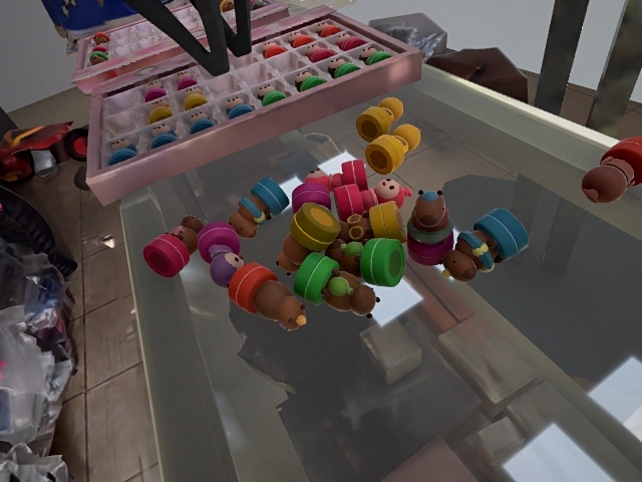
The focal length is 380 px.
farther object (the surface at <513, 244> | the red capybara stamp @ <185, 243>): the red capybara stamp @ <185, 243>
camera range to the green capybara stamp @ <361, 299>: 0.16 m
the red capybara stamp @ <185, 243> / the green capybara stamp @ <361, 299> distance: 0.11 m
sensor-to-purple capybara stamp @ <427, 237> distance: 0.17 m
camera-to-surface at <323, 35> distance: 0.39 m
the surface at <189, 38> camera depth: 0.26 m
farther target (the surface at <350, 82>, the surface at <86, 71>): the surface at <86, 71>
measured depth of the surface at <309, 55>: 0.37 m
